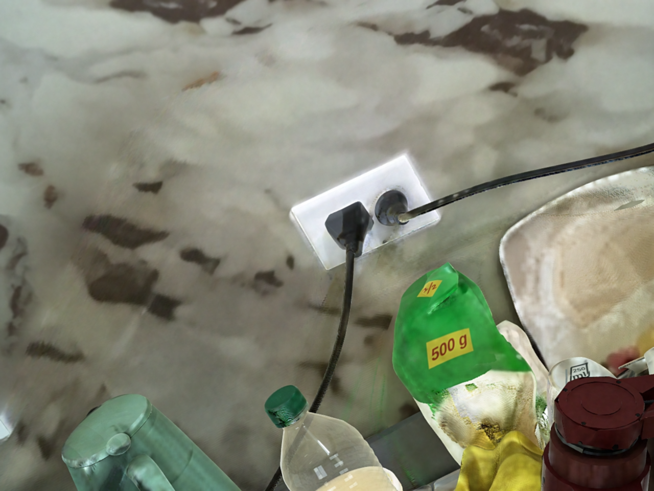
The distance separating the green-white bag at (475, 362) and the black power cord at (394, 206) is roughly 0.16 metres.
The black power cord at (394, 206) appears at a camera distance of 2.20 metres.
In camera coordinates, the green-white bag at (475, 362) has a depth of 2.20 metres.
Pixel (109, 406) has a depth from the camera of 2.18 metres.
